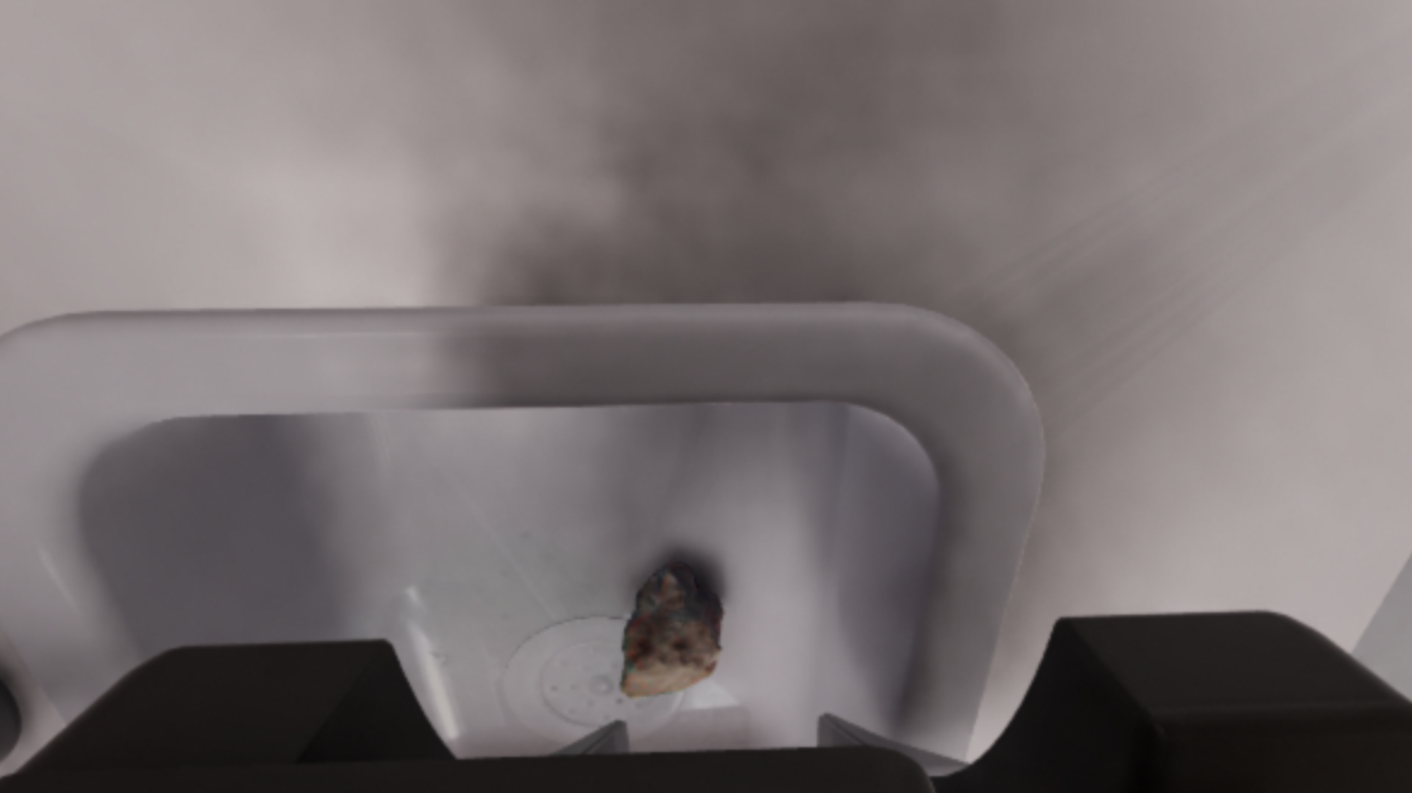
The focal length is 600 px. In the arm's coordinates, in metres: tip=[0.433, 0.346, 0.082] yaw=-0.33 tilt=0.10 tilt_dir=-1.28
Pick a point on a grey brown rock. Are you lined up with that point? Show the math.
Grey brown rock: at (673, 623)
Spot straight below the gripper: (710, 609)
Error right in the image ≈ -0.010 m
Error up in the image ≈ 0.003 m
Image right, in the arm's axes = (cos(yaw), sin(yaw)) = (cos(-0.33), sin(-0.33)) = (0.946, -0.324)
Image up, in the arm's axes = (-sin(yaw), cos(yaw)) = (0.324, 0.946)
Move = error right × image right + error up × image up = -0.010 × (0.946, -0.324) + 0.003 × (0.324, 0.946) = (-0.008, 0.006) m
New position = tip + move = (0.433, 0.346) + (-0.008, 0.006) = (0.425, 0.352) m
Distance to move = √((-0.008)² + 0.006²) = 0.010 m
Lined up (within 0.02 m)? 0.010 < 0.02, so yes
